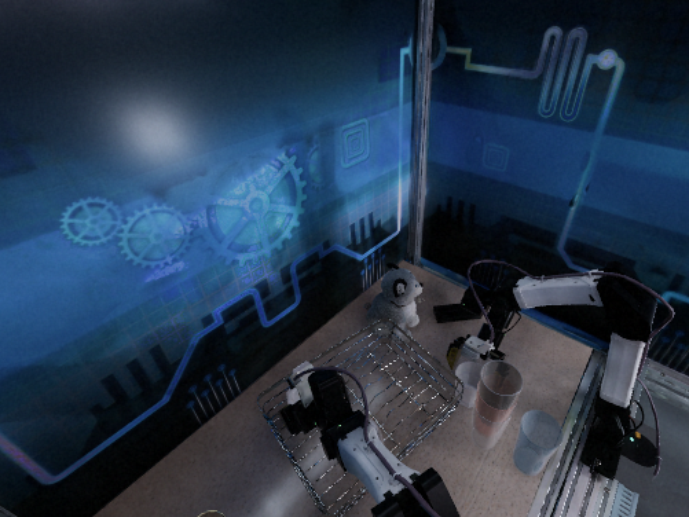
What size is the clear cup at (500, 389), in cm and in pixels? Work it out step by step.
Physical size ≈ 9.6 cm
Edges: (500, 360), (500, 409)
Apparent size = 409 − 360 = 49 px
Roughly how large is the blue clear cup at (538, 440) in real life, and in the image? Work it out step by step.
Physical size ≈ 14.3 cm
Edges: (530, 475), (546, 412)
Apparent size = √((546 − 530)² + (475 − 412)²) = 65 px
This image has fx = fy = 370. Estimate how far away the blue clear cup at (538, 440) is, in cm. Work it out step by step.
Distance = focal length × physical size ÷ apparent size = 370 × 14.3 ÷ 65 = 81.4 cm
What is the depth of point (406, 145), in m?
1.190
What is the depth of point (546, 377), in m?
1.015
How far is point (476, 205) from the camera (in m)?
1.202
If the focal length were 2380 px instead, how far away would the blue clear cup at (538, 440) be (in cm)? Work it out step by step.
Distance = focal length × physical size ÷ apparent size = 2380 × 14.3 ÷ 65 = 523.6 cm
